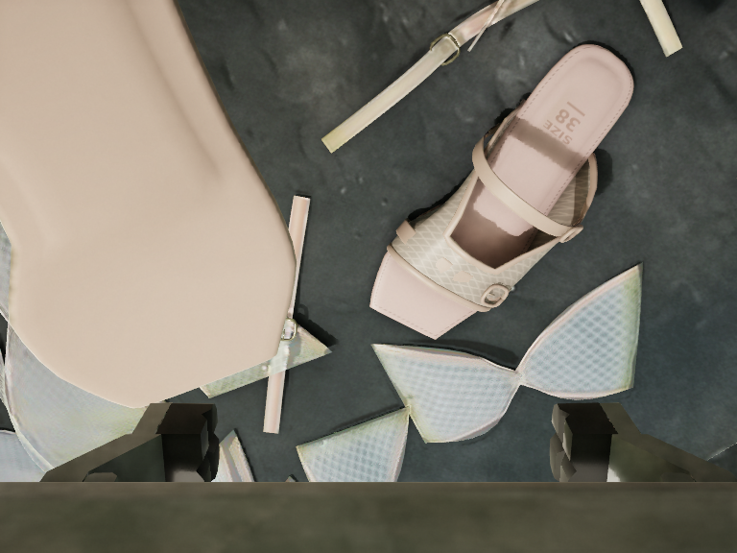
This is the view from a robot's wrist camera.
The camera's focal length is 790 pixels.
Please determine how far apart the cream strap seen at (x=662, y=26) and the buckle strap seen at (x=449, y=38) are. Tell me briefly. About 14.9 centimeters.
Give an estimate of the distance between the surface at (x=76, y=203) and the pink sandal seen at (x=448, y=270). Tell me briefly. Looks like 37.9 centimeters.
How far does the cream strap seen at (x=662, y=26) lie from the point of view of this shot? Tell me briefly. About 54.9 centimeters.
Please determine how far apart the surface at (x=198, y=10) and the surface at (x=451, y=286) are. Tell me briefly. That's roughly 26.5 centimeters.
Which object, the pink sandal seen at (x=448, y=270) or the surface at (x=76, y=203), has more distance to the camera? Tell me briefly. The pink sandal seen at (x=448, y=270), I'd say.
